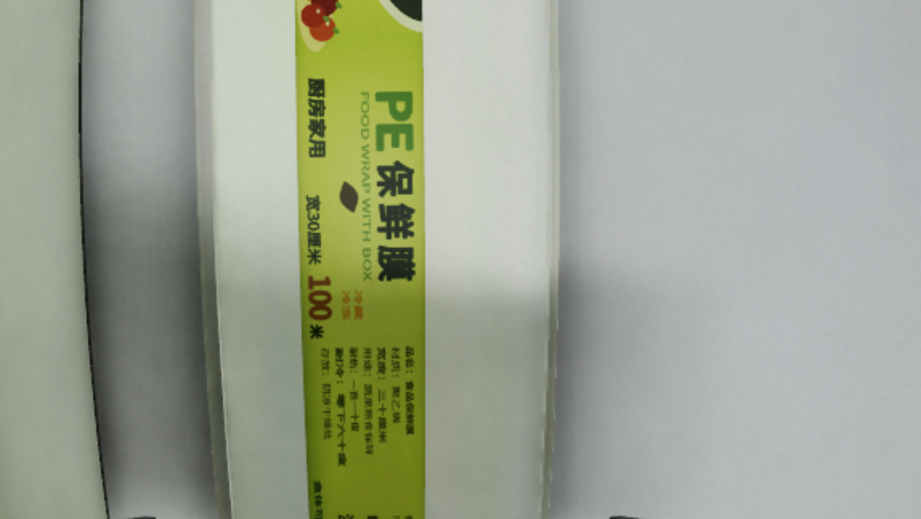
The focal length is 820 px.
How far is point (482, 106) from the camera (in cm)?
17.9
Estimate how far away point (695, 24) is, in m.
0.203
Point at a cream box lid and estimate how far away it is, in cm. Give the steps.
Location: (321, 404)
Endpoints: (197, 189), (559, 189)
Size in pixels = 559 - 197 = 362 px
Real size ~ 8.5 cm
Distance from the camera = focal length * real size / size in pixels = 820 * 8.5 / 362 = 19.3 cm
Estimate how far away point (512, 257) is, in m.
0.184
